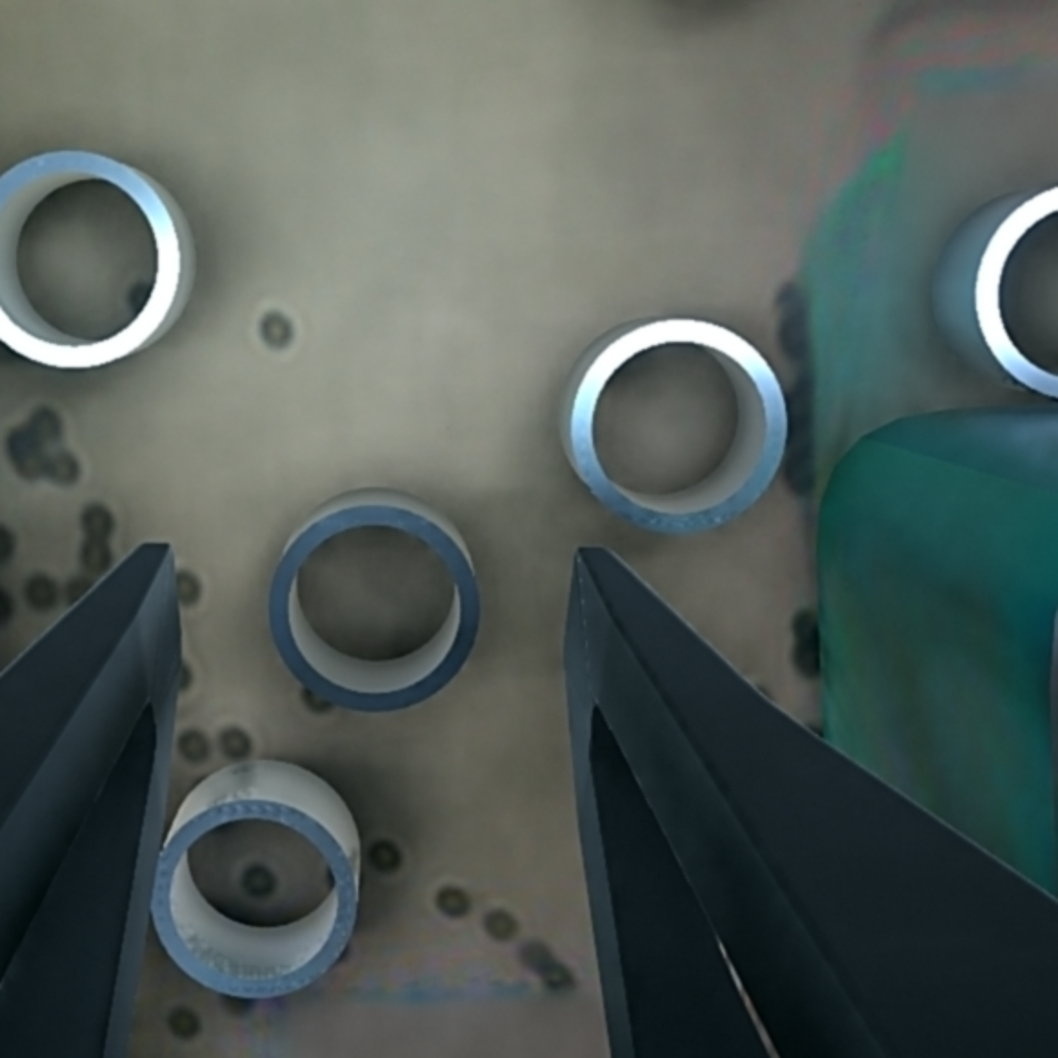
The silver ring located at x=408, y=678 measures 0.9 inches across.
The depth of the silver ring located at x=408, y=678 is 5.5 inches.
